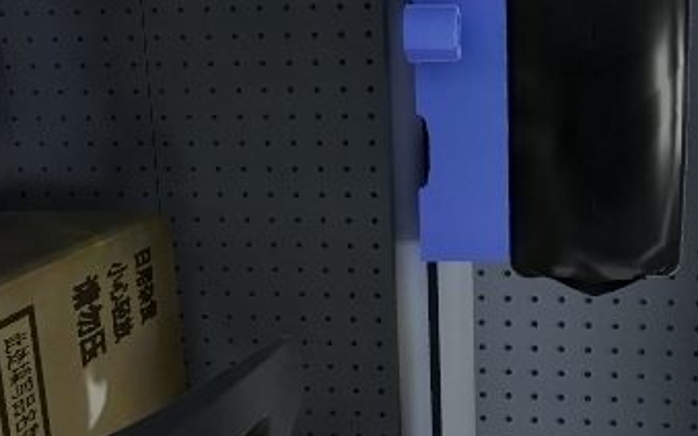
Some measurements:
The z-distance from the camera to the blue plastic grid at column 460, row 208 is 17.6 cm.
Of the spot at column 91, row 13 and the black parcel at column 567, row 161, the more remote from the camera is the spot at column 91, row 13.
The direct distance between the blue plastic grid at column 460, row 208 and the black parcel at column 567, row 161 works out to 3.9 cm.
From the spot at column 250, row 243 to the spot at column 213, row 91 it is 15.0 cm.
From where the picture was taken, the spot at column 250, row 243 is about 57.1 cm away.
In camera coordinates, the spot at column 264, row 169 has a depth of 54.5 cm.
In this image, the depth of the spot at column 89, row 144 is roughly 59.1 cm.
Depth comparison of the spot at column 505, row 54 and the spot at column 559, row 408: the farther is the spot at column 559, row 408.
